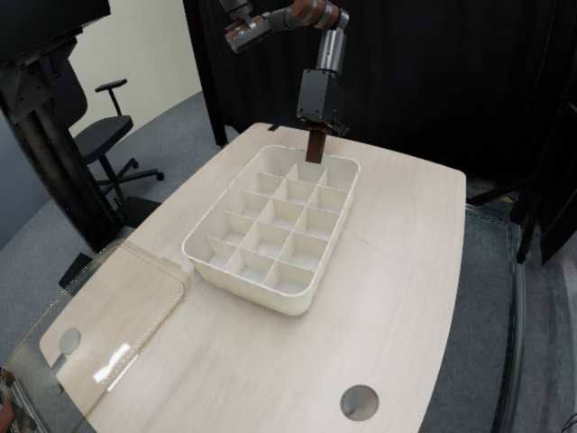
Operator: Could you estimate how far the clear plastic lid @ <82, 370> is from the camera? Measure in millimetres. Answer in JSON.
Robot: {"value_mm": 185}
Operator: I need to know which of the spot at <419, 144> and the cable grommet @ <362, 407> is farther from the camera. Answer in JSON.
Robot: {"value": "spot at <419, 144>"}
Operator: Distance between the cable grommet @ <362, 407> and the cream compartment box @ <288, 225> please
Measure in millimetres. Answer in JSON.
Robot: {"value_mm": 324}
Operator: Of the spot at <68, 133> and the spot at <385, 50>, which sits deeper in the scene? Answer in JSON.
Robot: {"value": "spot at <385, 50>"}
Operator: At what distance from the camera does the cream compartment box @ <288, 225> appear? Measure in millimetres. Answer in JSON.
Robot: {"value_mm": 494}
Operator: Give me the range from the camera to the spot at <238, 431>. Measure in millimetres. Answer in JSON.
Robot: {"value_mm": 265}
